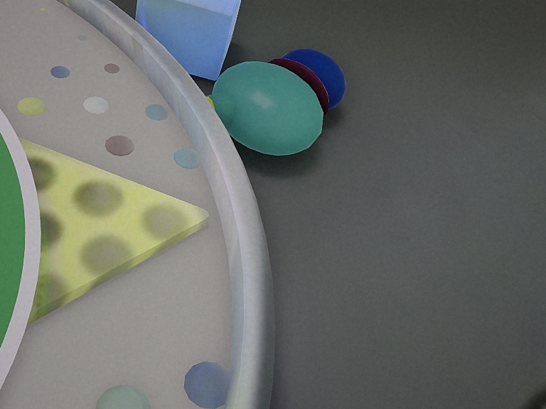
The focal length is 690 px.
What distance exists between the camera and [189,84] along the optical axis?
0.180 m

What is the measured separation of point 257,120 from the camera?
18.8 cm

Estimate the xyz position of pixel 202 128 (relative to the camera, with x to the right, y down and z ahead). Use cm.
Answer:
(-1.8, -1.9, 17.1)

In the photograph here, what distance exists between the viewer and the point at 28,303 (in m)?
0.126

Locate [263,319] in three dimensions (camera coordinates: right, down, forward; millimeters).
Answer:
(-2, 23, 137)

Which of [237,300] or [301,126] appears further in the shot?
[301,126]

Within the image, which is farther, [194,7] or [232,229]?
[194,7]

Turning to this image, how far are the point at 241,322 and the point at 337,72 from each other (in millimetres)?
101

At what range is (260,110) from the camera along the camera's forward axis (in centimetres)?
18.8

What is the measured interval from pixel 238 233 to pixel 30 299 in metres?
0.046

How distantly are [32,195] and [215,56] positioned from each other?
8.9cm

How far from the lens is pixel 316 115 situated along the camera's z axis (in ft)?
0.639

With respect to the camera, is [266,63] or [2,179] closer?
[2,179]

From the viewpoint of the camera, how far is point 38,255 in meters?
0.133

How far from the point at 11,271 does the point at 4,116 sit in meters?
0.043

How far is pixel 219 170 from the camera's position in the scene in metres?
0.163

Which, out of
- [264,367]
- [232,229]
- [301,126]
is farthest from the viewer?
[301,126]

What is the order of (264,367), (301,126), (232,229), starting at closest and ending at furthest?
(264,367)
(232,229)
(301,126)

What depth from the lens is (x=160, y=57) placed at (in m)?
0.185

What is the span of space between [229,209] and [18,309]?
0.173ft

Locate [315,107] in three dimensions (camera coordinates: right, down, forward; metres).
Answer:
(0.012, -0.028, 0.195)

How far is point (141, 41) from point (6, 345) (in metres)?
0.098

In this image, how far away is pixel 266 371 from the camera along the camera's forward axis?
13.0 cm
